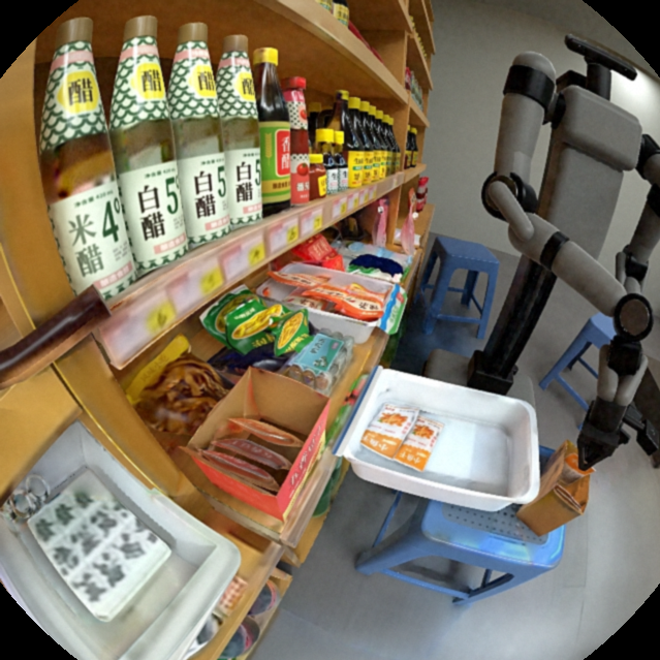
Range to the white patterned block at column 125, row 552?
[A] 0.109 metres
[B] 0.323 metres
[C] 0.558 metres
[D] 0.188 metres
D
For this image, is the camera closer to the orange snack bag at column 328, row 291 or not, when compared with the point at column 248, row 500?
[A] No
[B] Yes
A
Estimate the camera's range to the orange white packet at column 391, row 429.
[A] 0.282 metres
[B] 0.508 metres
B
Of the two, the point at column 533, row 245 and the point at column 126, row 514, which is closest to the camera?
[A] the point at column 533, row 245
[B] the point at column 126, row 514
B
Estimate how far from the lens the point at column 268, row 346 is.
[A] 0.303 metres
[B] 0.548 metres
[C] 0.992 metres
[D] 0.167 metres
B
